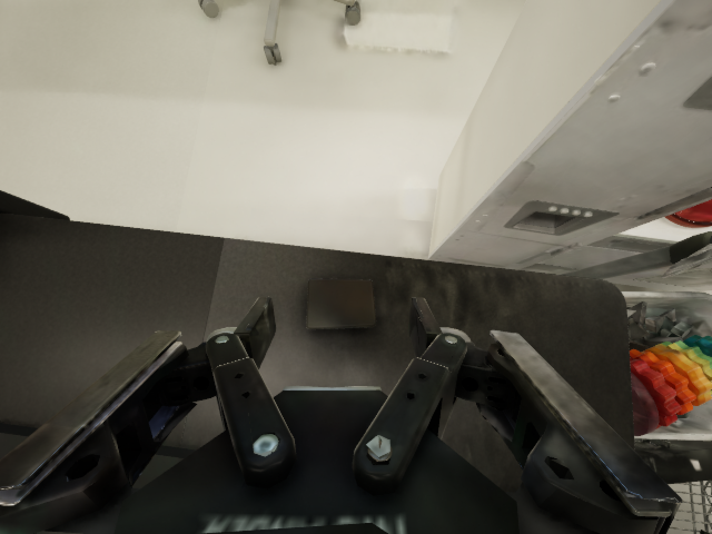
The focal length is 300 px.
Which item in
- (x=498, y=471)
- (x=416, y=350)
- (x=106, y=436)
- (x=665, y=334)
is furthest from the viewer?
(x=665, y=334)

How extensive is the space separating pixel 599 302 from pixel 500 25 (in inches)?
56.21

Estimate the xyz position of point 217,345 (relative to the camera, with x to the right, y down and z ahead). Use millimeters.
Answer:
(-51, 29, 110)

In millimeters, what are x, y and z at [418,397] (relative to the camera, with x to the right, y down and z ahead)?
(17, 35, 81)

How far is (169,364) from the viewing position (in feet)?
0.341

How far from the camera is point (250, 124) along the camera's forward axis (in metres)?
1.114

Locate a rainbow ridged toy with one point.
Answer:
(704, 385)

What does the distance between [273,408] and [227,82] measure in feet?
4.546

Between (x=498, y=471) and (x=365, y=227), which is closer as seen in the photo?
(x=498, y=471)

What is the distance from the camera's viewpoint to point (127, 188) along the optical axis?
1.071 metres

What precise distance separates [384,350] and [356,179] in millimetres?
927

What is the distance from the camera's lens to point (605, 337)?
0.693 ft

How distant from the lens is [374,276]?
0.224 meters

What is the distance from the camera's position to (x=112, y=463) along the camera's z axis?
0.069 meters

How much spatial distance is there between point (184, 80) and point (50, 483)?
1458mm

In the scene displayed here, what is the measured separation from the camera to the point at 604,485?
0.071 meters

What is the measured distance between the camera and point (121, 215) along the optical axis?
3.450 ft

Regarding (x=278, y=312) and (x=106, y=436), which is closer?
(x=106, y=436)
